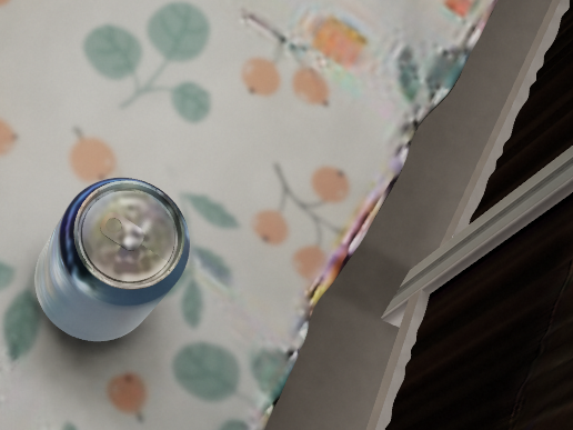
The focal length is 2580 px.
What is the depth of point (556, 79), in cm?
199.1
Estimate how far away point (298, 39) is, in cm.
142.6
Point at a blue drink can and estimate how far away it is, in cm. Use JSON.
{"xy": [84, 276], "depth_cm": 126.3}
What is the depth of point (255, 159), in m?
1.405
